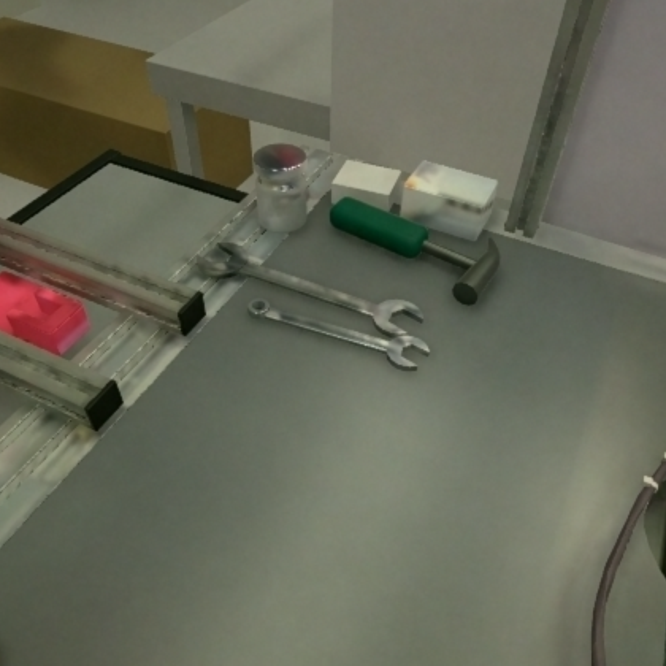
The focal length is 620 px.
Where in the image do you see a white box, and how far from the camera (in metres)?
(435, 208), 0.604 metres

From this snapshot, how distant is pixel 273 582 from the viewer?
1.206 ft

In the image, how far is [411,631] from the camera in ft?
1.15

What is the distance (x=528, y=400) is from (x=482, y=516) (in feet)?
0.36

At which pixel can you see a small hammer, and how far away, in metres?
[349,218], 0.595 metres

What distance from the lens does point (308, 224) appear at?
24.54 inches

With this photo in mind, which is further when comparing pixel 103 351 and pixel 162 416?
pixel 103 351

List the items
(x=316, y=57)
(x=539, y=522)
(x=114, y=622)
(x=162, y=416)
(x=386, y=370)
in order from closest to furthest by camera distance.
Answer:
1. (x=114, y=622)
2. (x=539, y=522)
3. (x=162, y=416)
4. (x=386, y=370)
5. (x=316, y=57)

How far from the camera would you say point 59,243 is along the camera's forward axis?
551 millimetres

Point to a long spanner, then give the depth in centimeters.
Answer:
(387, 311), 52.8 centimeters

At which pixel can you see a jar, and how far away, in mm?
[284,200], 584 mm

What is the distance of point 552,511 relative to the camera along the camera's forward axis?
407 millimetres

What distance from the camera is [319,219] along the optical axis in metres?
0.63

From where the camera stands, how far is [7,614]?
350 mm

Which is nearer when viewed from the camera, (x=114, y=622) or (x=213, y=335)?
(x=114, y=622)

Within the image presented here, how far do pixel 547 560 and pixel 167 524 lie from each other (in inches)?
9.42

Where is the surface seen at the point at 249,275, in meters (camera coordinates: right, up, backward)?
(-0.074, 0.051, -0.560)

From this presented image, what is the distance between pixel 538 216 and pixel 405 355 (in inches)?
8.38

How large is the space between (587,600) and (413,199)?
0.38 metres

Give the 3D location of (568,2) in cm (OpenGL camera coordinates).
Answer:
(17.8, 24.9, -48.1)

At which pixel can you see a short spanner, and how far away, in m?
(286, 317), 0.520 m

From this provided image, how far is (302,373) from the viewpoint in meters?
0.48
